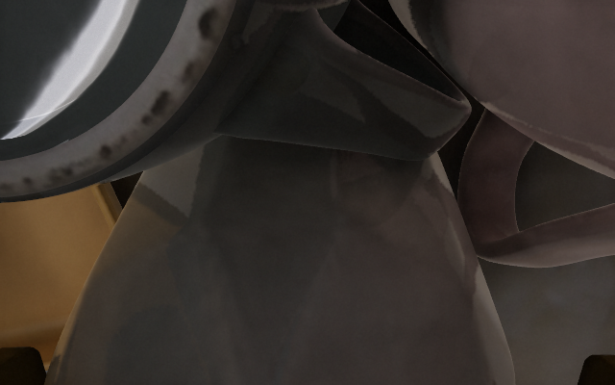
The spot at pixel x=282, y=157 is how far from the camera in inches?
Approximately 3.6 inches.
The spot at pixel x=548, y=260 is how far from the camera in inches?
Approximately 4.1 inches.
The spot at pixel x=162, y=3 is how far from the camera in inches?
Approximately 1.6 inches.
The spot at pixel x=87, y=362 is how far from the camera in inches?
Approximately 2.8 inches.
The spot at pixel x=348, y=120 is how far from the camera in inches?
Approximately 2.8 inches.
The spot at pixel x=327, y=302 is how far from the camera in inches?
Approximately 2.6 inches.
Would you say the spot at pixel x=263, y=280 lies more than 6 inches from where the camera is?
no
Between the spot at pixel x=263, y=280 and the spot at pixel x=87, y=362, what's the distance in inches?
Close to 1.0 inches.
